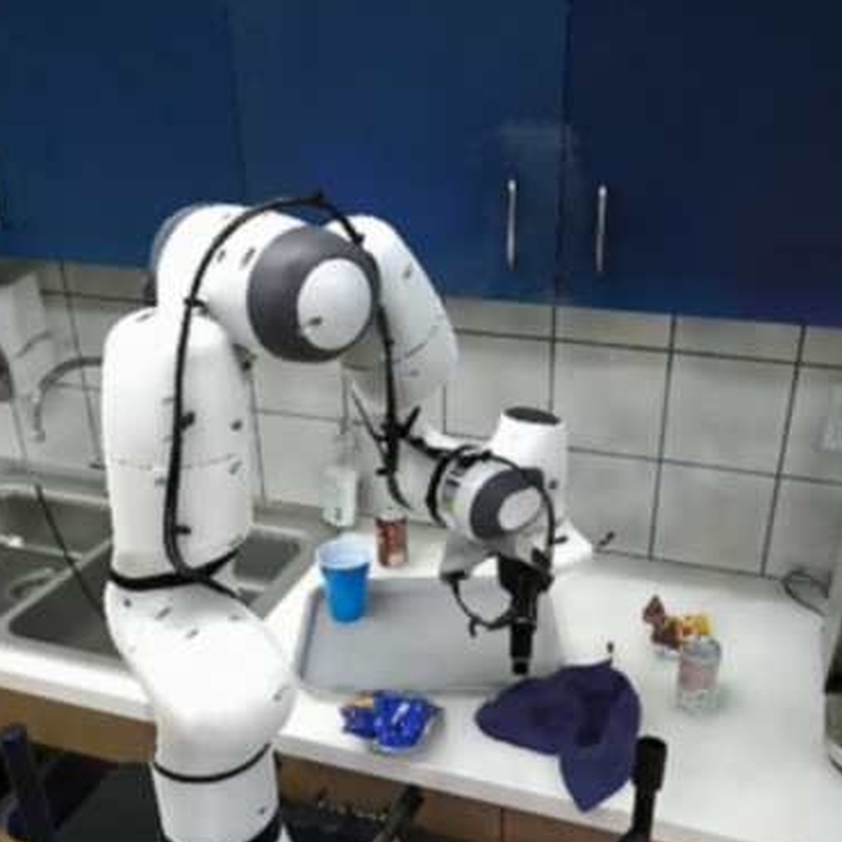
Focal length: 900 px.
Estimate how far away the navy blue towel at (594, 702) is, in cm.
121.0
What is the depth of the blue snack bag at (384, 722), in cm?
120.3
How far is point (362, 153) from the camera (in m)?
1.14
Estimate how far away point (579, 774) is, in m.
1.15
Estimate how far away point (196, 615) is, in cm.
74.5
